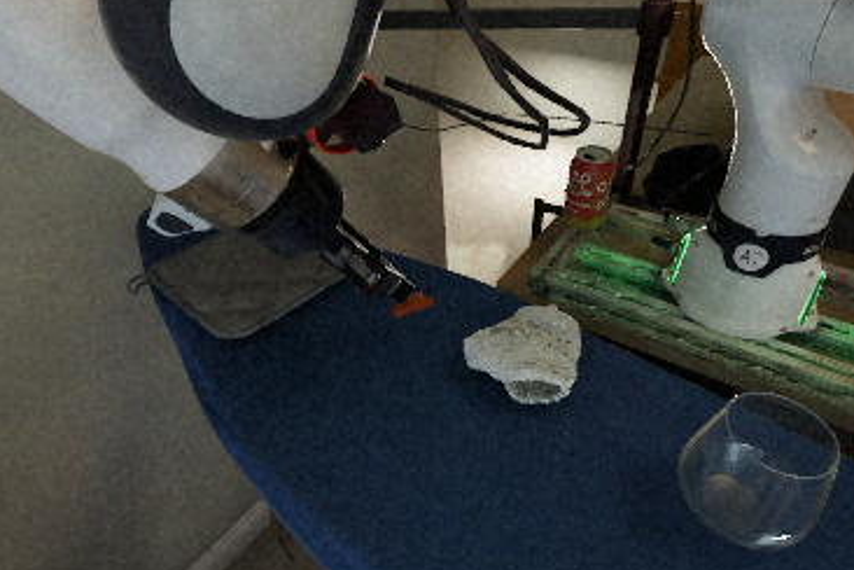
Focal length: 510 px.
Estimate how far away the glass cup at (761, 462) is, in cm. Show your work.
Physical span ≈ 11.1 cm
Endpoints: (723, 539), (793, 399)
Span in pixels = √((793 - 723)² + (539 - 399)²) = 157 px
Depth = focal length · physical span / span in pixels = 510 · 11.1 / 157 = 36.1 cm
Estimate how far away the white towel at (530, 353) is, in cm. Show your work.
Physical span ≈ 11.6 cm
Endpoints: (464, 353), (581, 353)
Span in pixels = 581 - 464 = 117 px
Depth = focal length · physical span / span in pixels = 510 · 11.6 / 117 = 50.6 cm
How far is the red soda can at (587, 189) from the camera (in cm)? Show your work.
Physical span ≈ 12.8 cm
Endpoints: (582, 231), (594, 144)
Span in pixels = √((594 - 582)² + (231 - 144)²) = 88 px
Depth = focal length · physical span / span in pixels = 510 · 12.8 / 88 = 74.2 cm
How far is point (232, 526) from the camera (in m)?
1.240
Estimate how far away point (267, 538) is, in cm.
130.8
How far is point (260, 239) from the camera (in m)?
0.364
